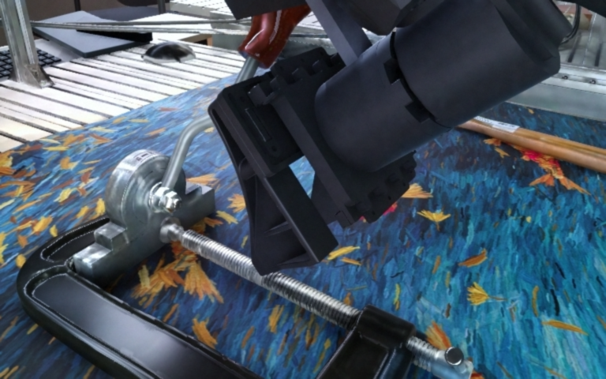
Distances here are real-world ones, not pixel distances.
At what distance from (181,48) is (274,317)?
0.75 meters

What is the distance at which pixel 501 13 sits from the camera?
191 millimetres

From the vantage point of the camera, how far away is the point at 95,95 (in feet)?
2.63

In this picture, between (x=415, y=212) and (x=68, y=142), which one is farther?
(x=68, y=142)

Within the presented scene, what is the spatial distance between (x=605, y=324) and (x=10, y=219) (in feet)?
1.74

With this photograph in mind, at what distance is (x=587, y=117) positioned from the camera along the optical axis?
792 millimetres

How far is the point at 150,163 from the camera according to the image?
0.41 m

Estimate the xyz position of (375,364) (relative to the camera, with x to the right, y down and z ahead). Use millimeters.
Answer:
(48, 114, 325)

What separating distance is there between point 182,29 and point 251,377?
0.78 metres

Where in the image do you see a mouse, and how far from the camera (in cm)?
(173, 47), 98.3 cm

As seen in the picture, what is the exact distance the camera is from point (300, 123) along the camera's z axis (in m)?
0.25

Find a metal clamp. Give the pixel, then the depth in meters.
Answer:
(146,178), 0.408 meters

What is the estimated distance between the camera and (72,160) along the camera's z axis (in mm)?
597

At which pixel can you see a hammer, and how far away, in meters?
[566,151], 0.632 meters

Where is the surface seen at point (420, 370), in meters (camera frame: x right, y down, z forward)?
(0.080, 0.123, 0.340)

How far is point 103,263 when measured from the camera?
0.40m

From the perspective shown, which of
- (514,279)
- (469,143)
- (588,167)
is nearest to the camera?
(514,279)

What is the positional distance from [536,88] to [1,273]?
79.5cm

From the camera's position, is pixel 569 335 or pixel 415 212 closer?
pixel 569 335

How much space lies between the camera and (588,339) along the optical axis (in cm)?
36.8
